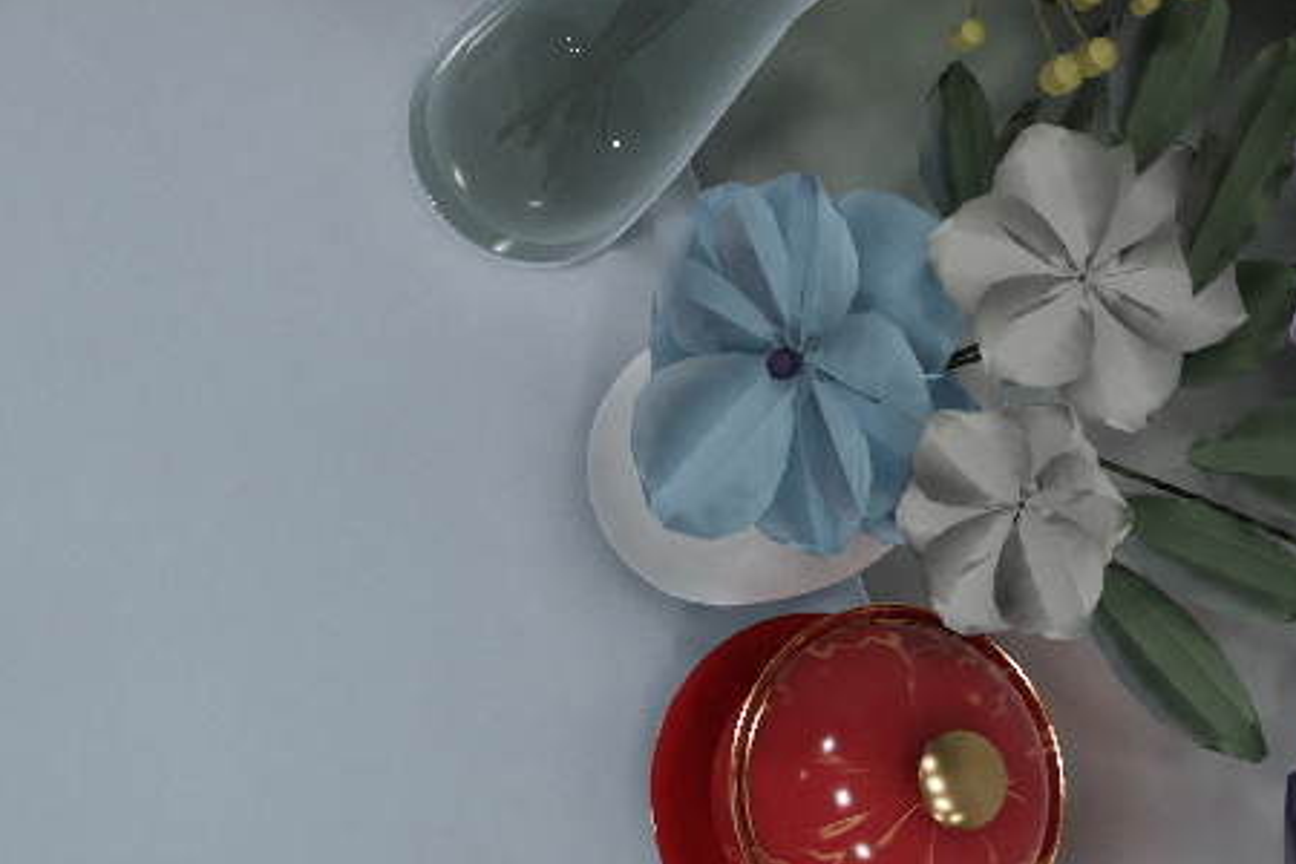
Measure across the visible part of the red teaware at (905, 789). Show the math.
Physical size ≈ 9.3 cm
Edges: (740, 789), (1047, 789)
Apparent size = 1047 − 740 = 307 px
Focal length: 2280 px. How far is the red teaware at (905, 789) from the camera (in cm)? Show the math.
Depth = focal length × physical size / apparent size = 2280 × 9.3 / 307 = 69.1 cm
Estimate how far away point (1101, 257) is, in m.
0.485
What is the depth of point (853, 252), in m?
0.523
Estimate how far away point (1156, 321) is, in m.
0.479
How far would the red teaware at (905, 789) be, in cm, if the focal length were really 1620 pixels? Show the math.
Depth = focal length × physical size / apparent size = 1620 × 9.3 / 307 = 49.1 cm
